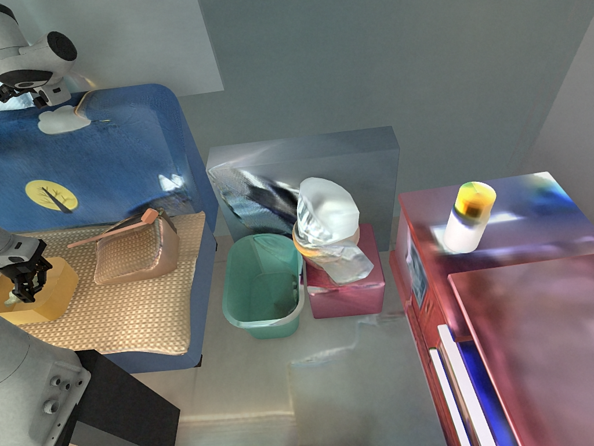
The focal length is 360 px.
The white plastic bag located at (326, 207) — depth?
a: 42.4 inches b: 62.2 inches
a: 42.4 inches
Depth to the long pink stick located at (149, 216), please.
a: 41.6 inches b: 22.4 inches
a: 41.6 inches
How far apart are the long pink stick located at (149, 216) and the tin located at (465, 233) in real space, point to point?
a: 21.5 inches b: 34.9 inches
b: 34.9 inches
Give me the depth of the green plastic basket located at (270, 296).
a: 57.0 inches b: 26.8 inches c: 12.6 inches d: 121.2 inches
a: 57.0 inches
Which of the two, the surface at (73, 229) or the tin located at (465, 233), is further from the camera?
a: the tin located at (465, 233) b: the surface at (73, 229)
b: the surface at (73, 229)
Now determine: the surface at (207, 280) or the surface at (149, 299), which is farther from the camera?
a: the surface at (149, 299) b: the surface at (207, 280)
b: the surface at (207, 280)
